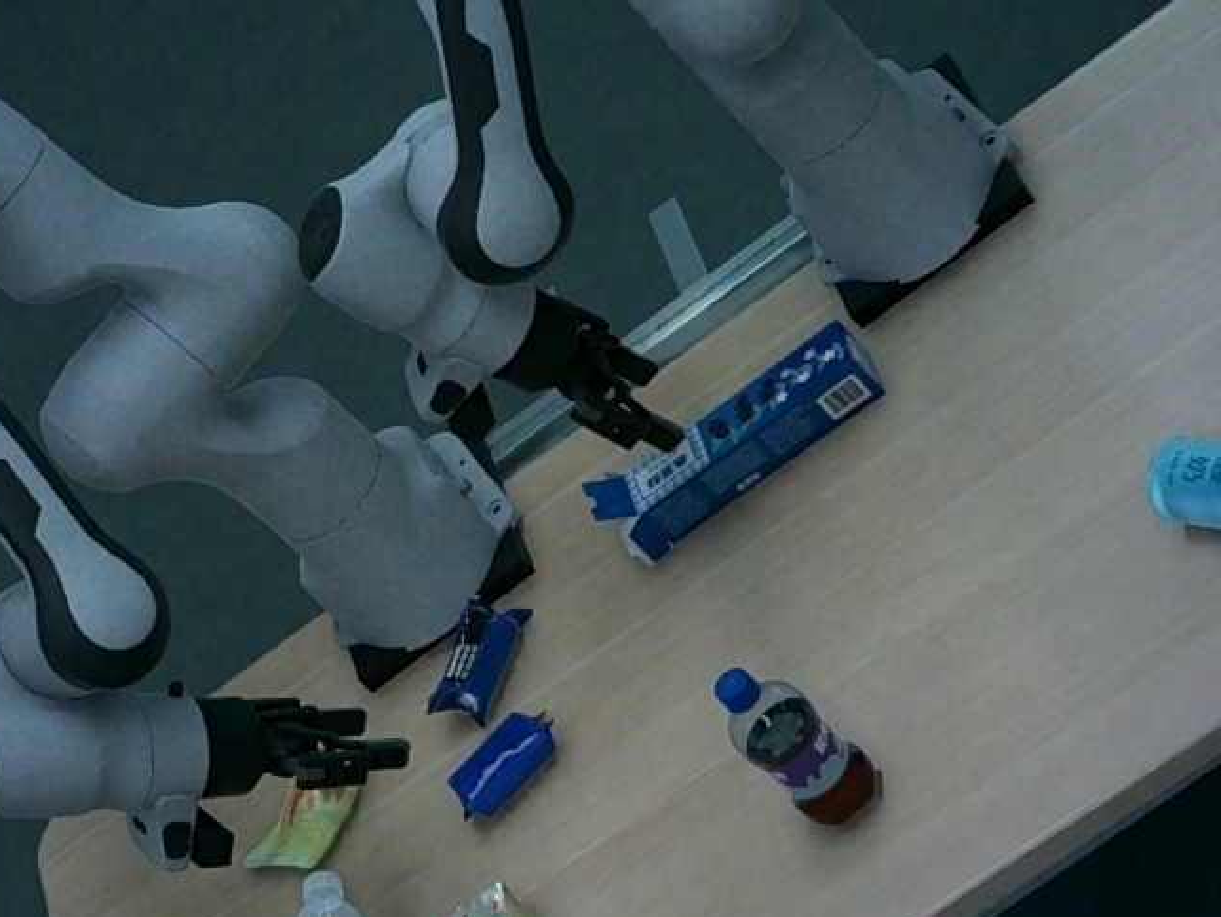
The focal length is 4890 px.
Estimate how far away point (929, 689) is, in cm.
359.5
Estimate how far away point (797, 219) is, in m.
3.855
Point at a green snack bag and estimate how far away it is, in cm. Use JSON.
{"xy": [310, 820], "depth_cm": 390.8}
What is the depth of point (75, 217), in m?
3.705
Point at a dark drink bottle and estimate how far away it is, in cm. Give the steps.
Location: (767, 731)
Edges: (777, 782), (829, 726)
Apparent size = √((829 - 777)² + (782 - 726)²) = 76 px
Real size ≈ 5.5 cm
Distance from the camera = focal length × real size / apparent size = 4890 × 5.5 / 76 = 353.9 cm
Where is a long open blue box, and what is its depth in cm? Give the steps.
Location: (818, 390)
Edges: (625, 519), (870, 359)
Apparent size = √((870 - 625)² + (519 - 359)²) = 293 px
Real size ≈ 22.9 cm
Distance from the camera = focal length × real size / apparent size = 4890 × 22.9 / 293 = 382.2 cm
